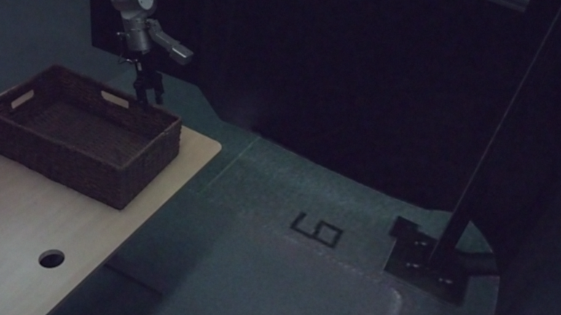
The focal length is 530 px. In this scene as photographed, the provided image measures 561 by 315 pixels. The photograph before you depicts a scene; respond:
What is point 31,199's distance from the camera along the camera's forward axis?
1.207 metres

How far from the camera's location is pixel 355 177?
2402 mm

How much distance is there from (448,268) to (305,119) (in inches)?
34.22

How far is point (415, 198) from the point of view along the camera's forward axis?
2329 mm

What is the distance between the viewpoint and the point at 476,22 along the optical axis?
1833 millimetres

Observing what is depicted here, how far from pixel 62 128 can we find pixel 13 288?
19.80 inches

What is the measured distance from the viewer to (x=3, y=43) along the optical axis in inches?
110.09

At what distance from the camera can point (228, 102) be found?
2.522m

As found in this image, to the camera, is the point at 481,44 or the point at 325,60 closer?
the point at 481,44

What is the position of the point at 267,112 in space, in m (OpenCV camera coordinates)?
(-0.061, -0.206, 2.449)

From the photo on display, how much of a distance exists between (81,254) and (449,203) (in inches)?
66.53

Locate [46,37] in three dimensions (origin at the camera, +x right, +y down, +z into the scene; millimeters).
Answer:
(-1257, -644, 2914)

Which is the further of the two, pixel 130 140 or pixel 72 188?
pixel 130 140

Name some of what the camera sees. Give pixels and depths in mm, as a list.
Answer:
- brown wicker basket [67, 111]: 1459 mm

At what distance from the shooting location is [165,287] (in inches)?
69.36

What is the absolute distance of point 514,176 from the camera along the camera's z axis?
6.832 feet

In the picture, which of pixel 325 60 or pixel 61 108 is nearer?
pixel 61 108

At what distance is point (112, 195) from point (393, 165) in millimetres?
1378
